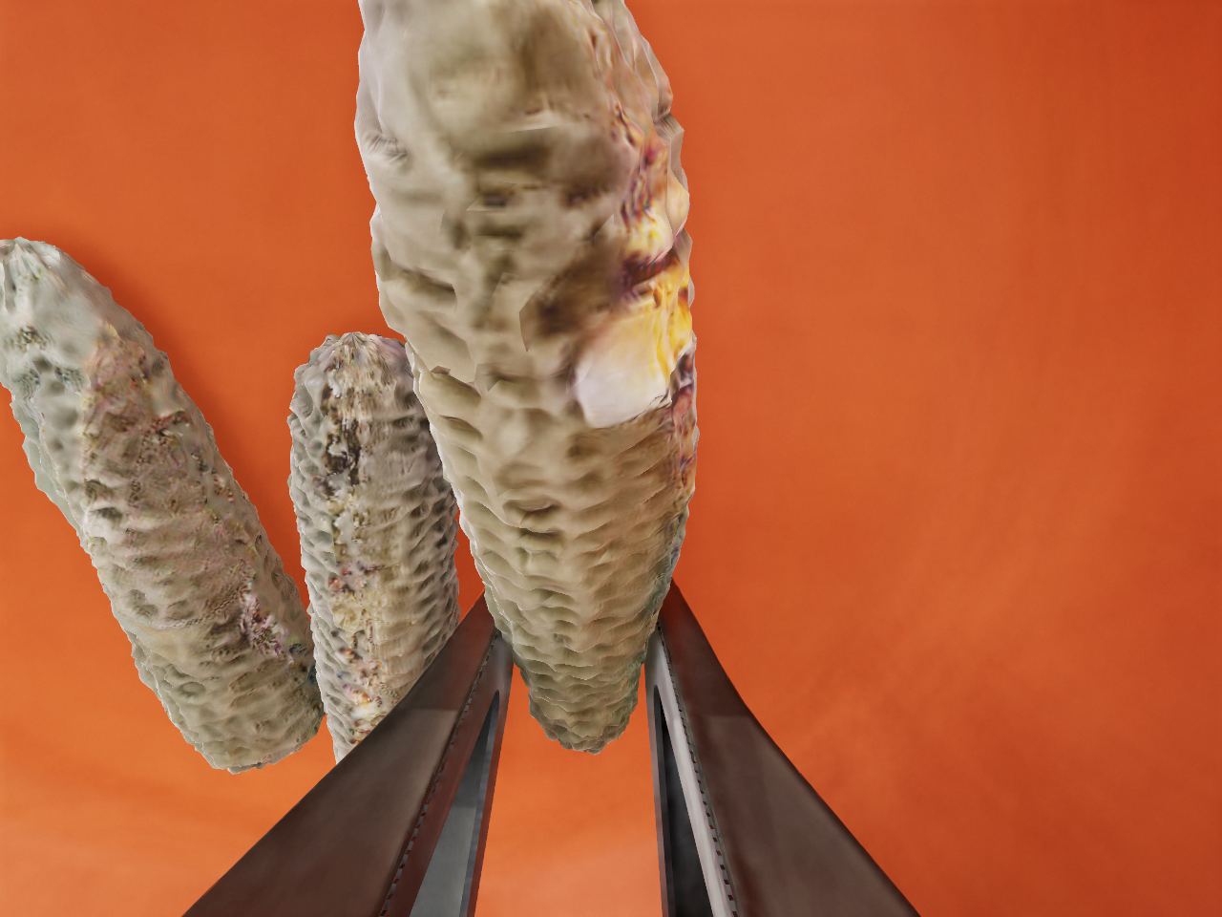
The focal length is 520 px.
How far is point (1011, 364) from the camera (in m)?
0.09
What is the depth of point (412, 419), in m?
0.08
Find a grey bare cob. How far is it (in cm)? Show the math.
Pixel: (170, 593)
Endpoints: (8, 239), (286, 757)
Apparent size = sqrt((286 - 8)^2 + (757 - 239)^2) = 588 px
Actual size: about 10.2 cm
Distance from the camera = focal length * actual size / apparent size = 520 * 10.2 / 588 = 9.0 cm
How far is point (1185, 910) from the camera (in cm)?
8.4
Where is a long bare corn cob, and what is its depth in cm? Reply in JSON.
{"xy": [512, 155], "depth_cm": 3.3}
